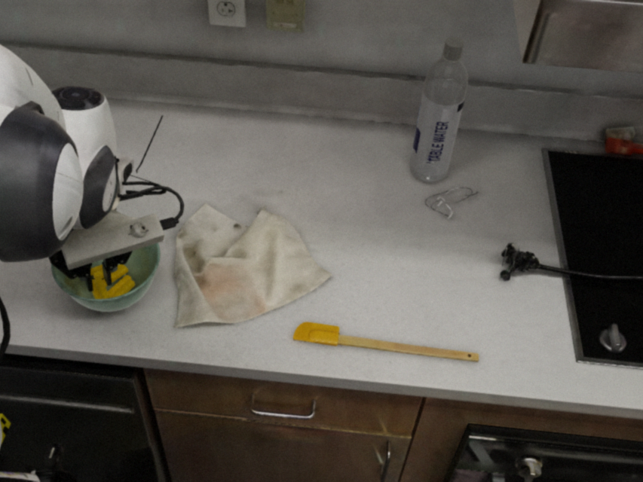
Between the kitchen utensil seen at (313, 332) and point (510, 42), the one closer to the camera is the kitchen utensil seen at (313, 332).
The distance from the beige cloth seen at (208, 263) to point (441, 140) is 47 cm.
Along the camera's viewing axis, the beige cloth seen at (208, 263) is 124 cm out.
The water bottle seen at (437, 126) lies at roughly 132 cm from the camera.
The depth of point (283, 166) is 145 cm.
